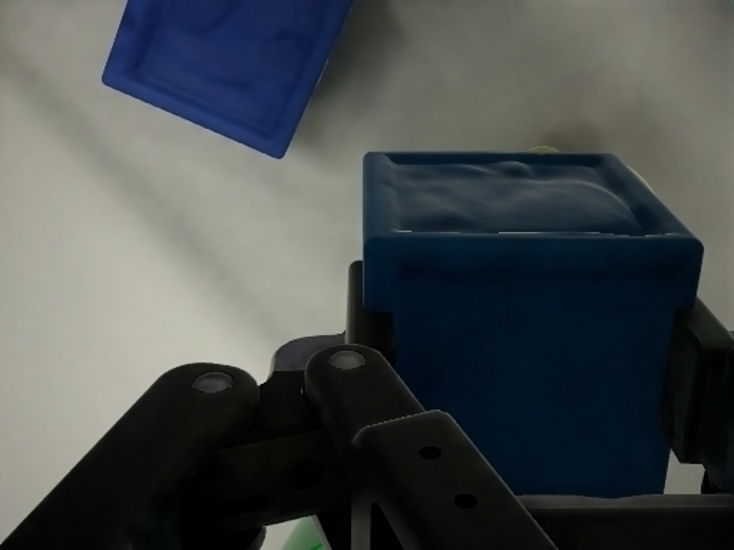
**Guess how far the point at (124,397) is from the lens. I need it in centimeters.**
34.6 centimetres

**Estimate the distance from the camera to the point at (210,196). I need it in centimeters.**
31.3 centimetres

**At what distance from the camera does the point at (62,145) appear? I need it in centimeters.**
30.5 centimetres

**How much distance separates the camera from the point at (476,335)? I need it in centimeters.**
14.8 centimetres

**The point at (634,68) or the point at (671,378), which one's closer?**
The point at (671,378)

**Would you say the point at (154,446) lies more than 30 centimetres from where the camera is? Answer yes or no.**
No

